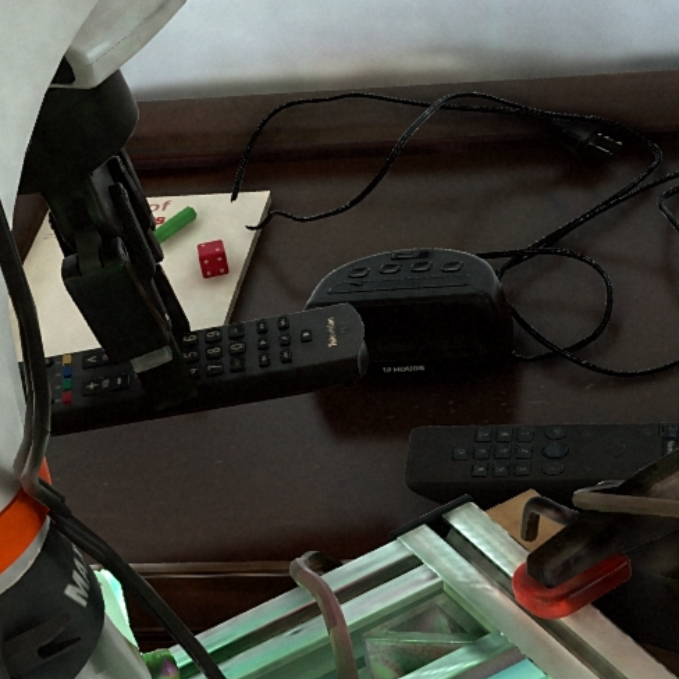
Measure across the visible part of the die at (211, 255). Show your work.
True size ≈ 1.8 cm
Opposite edges: (209, 242), (216, 276)
Size in pixels = √((216 - 209)² + (276 - 242)²) = 35 px
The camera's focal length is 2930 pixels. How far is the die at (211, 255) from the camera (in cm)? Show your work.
Depth = focal length · true size / size in pixels = 2930 · 1.8 / 35 = 150.7 cm
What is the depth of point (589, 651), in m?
1.09
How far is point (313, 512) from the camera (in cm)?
134.0
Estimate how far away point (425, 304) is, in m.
1.39
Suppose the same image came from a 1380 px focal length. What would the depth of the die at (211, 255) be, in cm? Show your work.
Depth = focal length · true size / size in pixels = 1380 · 1.8 / 35 = 71.0 cm
